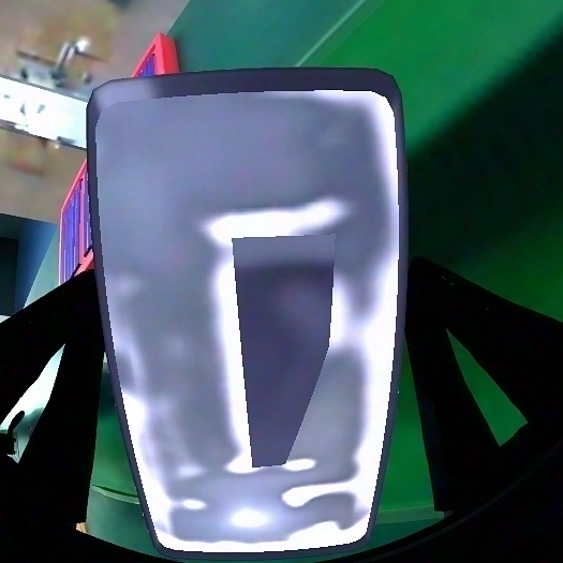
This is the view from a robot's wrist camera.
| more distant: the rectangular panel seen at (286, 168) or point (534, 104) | point (534, 104) |
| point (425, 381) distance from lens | 93 millimeters |
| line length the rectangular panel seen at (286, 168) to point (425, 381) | 65 millimeters |
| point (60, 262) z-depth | 849 millimeters |
